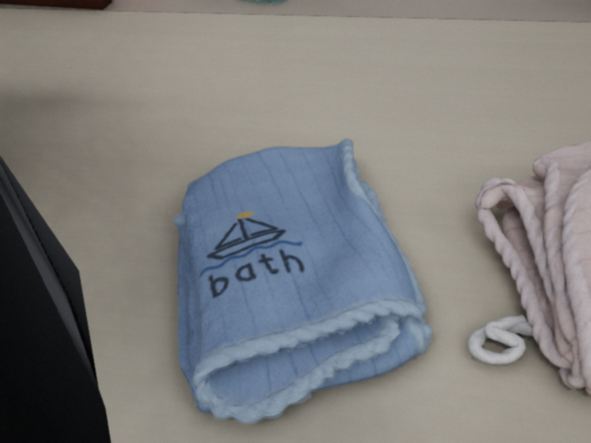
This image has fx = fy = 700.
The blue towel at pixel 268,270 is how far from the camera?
13.9 inches
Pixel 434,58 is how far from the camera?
23.0 inches
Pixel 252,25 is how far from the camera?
26.2 inches
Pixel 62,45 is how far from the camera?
26.1 inches
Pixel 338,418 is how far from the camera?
12.7 inches
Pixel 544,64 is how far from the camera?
22.2 inches
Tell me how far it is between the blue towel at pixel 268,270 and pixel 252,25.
14.9 inches
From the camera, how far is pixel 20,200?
4.5 inches
